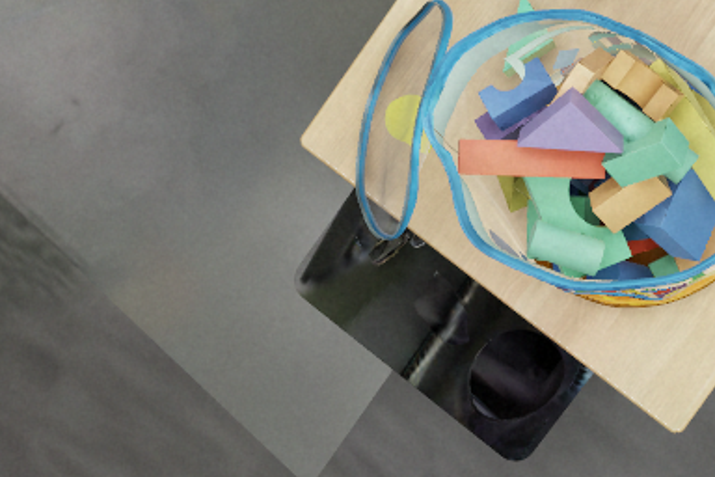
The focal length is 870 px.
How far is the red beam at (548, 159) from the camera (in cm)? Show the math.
True size ≈ 14.5 cm
Edges: (458, 156), (601, 161)
Size in the image = √((601 − 458)² + (161 − 156)²) = 143 px
Depth = focal length × true size ÷ size in the image = 870 × 14.5 ÷ 143 = 88.2 cm
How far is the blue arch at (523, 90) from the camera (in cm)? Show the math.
True size ≈ 7.5 cm
Edges: (487, 113), (549, 76)
Size in the image = √((549 − 487)² + (113 − 76)²) = 72 px
Depth = focal length × true size ÷ size in the image = 870 × 7.5 ÷ 72 = 90.6 cm
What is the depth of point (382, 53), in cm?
115.6
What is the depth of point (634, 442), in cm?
196.1
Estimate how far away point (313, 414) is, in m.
2.149
